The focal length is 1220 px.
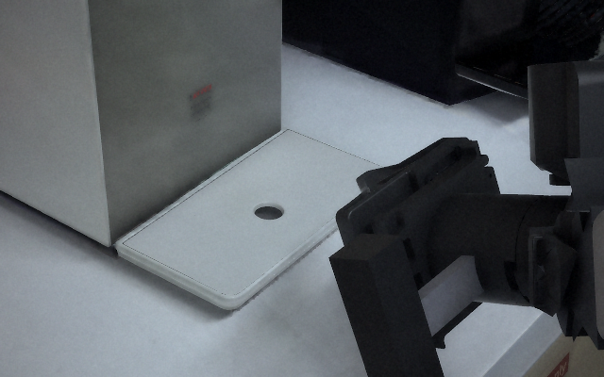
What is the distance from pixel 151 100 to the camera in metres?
0.77

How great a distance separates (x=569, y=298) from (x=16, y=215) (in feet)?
1.50

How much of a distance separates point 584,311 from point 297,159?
1.310 feet

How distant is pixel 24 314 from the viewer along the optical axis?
766 millimetres

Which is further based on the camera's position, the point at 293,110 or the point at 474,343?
the point at 293,110

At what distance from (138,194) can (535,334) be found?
27.2 cm

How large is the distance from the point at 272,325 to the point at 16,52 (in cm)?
23.3

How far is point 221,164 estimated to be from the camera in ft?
2.83

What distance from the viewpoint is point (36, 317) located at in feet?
2.51

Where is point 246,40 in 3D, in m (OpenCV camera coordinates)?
(-0.038, -0.100, 0.830)

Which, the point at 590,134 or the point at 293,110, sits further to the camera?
the point at 293,110

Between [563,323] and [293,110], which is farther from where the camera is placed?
[293,110]

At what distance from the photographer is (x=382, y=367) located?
582 millimetres

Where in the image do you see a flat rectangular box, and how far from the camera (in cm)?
(201, 251), 78.3 cm

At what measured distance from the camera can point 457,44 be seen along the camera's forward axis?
0.94 metres

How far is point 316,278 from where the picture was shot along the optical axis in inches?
31.43

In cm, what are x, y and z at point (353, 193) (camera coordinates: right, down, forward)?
(3.5, 0.4, 83.6)

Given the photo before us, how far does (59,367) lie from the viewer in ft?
2.39
